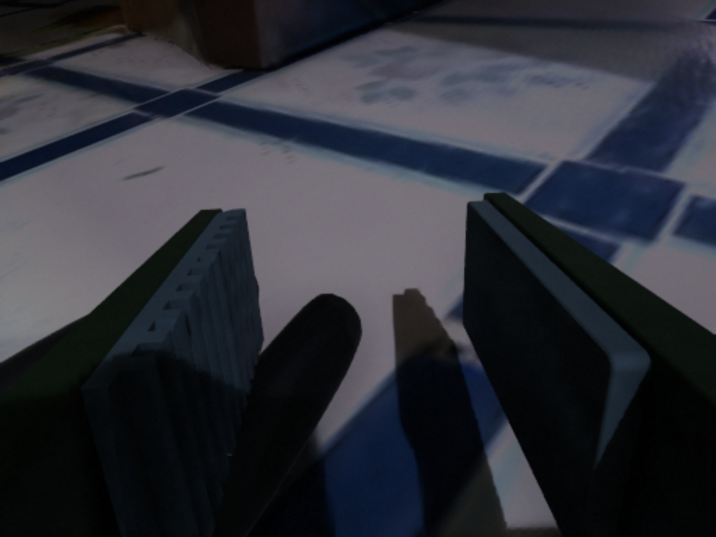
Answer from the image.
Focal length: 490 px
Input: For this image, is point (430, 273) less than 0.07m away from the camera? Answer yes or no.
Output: no
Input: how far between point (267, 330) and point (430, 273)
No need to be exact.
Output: roughly 0.04m
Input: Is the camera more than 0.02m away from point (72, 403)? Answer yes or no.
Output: yes
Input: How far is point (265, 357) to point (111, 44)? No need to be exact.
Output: roughly 0.48m
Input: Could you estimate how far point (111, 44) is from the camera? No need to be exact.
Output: roughly 0.45m
